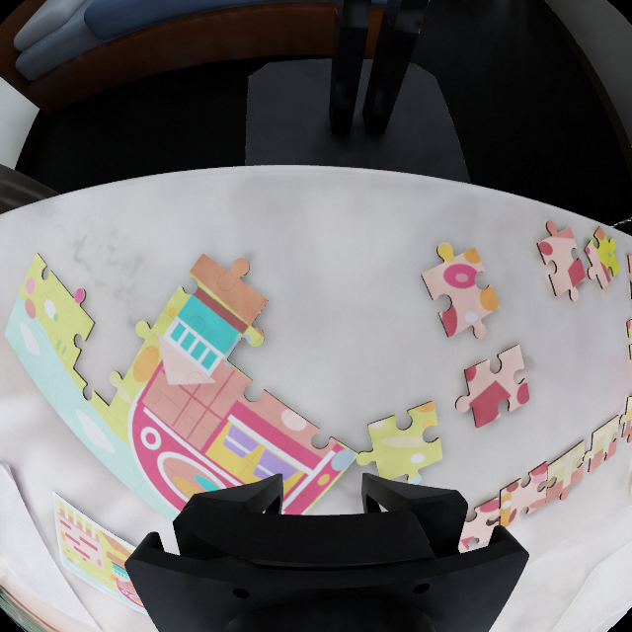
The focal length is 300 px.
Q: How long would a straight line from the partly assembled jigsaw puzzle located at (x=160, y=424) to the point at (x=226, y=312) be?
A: about 3.7 inches
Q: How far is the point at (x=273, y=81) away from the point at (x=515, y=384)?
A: about 37.7 inches
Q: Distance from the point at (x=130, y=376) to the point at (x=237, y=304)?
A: about 3.8 inches
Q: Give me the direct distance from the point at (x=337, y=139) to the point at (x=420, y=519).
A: about 31.8 inches
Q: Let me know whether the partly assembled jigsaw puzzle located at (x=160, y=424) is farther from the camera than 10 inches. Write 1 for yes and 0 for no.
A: 0
